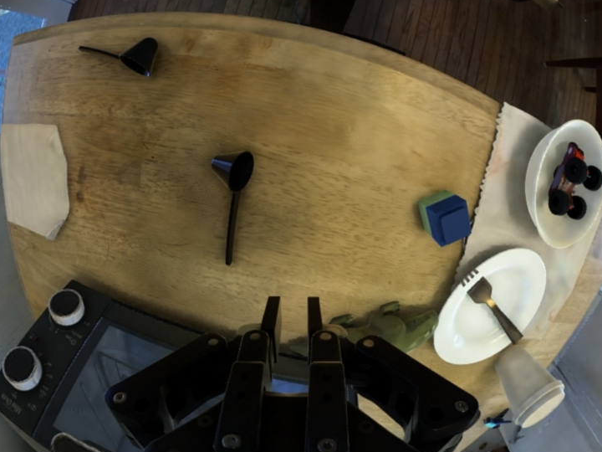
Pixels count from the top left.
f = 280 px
Prompt: Depth reading at the paper sheet at [38, 161]? Tell me briefly.
Response: Roughly 220 mm from the viewpoint.

Prompt: Which of these is closer to the viewer: the orange toy car at [576, 208] or the white lidded paper cup at [533, 376]? Answer in a sentence.
Response: That would be the orange toy car.

Prompt: Camera-to-blue toy brick at [455, 211] range? Tell me briefly.
Response: Depth: 197 mm.

Prompt: How far off is the spot at pixel [226, 286] from the orange toy car at [576, 208]? Tell me briefly.
Response: Roughly 402 mm in a straight line.

Prompt: Camera-wise, the spot at pixel [220, 208] or the spot at pixel [225, 305], which is closer? Answer in a sentence.
Response: It's the spot at pixel [220, 208].

Prompt: How far does the spot at pixel [180, 259] lie from the point of view of this shot? Tell me briefly.
Response: Somewhere near 264 mm.

Prompt: Between the spot at pixel [95, 263] and the spot at pixel [530, 102], what's closest to the camera? Tell me briefly.
Response: Closer: the spot at pixel [95, 263]

